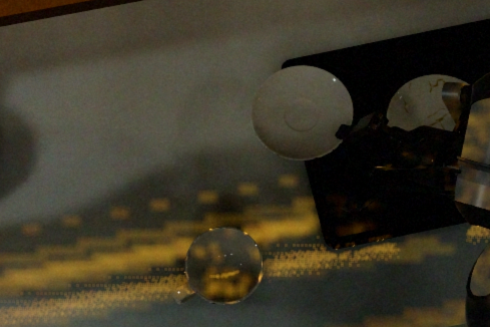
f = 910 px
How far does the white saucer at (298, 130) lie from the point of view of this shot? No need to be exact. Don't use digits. one hundred thirty-one centimetres
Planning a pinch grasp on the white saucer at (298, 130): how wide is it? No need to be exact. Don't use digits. fifteen centimetres
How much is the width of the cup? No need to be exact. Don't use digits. eleven centimetres
